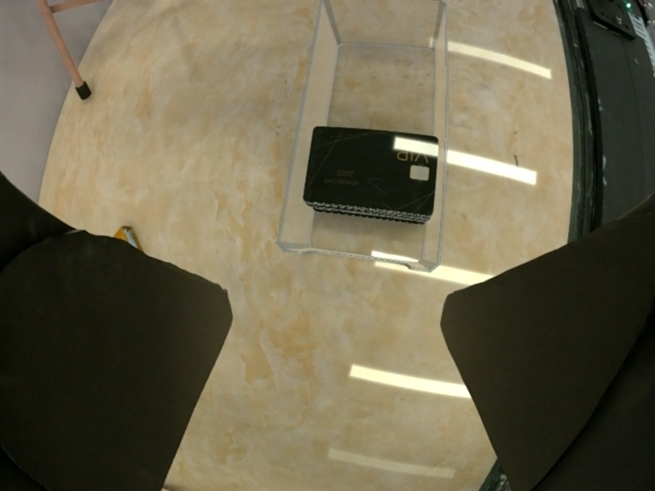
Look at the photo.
<question>Calculate the distance from point x=231, y=216 to the pink folding stand @ x=62, y=50.
A. 8.9 cm B. 70.8 cm C. 35.4 cm D. 17.7 cm</question>
<answer>C</answer>
<question>Distance of the pink folding stand @ x=62, y=50 from the lens?
A. 2.3 cm B. 10.4 cm C. 4.8 cm D. 22.3 cm</question>
<answer>D</answer>
<question>So how far away from us is point x=231, y=216 in this picture?
A. 11.8 cm B. 25.3 cm</question>
<answer>B</answer>
